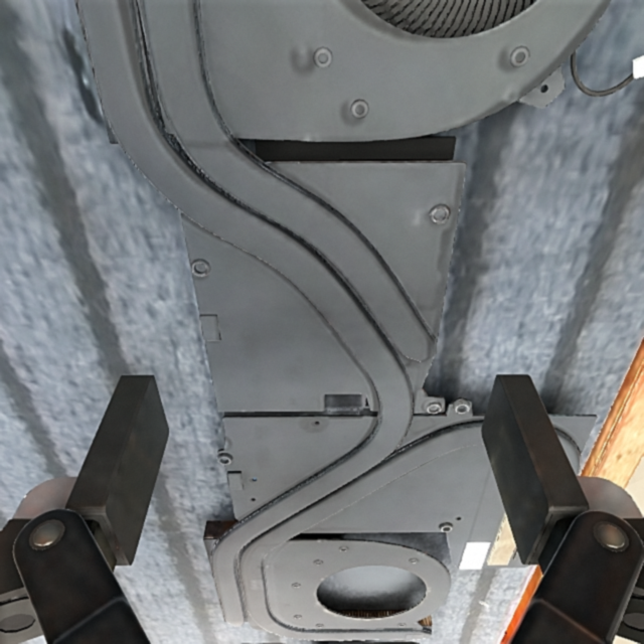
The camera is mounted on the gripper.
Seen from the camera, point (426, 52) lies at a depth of 10.1 cm.
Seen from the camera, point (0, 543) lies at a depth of 9.6 cm.
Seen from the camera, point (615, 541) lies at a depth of 9.0 cm.
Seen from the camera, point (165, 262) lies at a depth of 14.2 cm.
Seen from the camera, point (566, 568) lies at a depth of 8.7 cm.
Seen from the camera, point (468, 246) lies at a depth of 13.9 cm.
